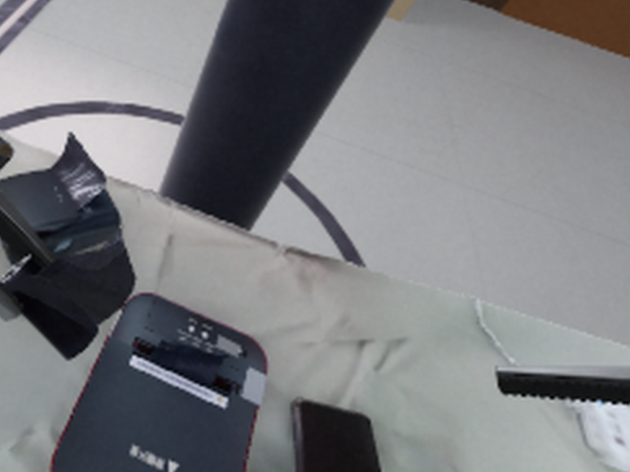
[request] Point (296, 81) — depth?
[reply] 0.612 metres.
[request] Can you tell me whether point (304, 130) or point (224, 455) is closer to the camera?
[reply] Point (224, 455).
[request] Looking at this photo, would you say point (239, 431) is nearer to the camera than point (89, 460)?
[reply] No.
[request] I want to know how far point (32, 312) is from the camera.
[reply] 0.243 metres.
